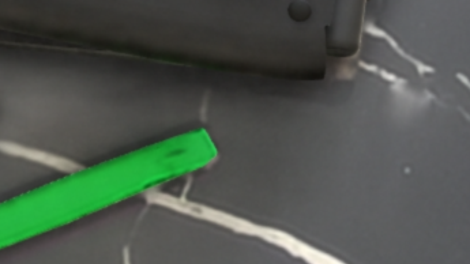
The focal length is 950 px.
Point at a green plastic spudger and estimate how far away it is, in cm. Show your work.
Location: (98, 192)
Endpoints: (46, 183), (63, 224)
Size in the image = √((63 - 46)² + (224 - 183)²) = 44 px
Real size ≈ 1.2 cm
Depth = focal length · real size / size in the image = 950 · 1.2 / 44 = 25.9 cm
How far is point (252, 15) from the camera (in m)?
0.23
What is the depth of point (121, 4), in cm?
23.5
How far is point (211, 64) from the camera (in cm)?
23.7
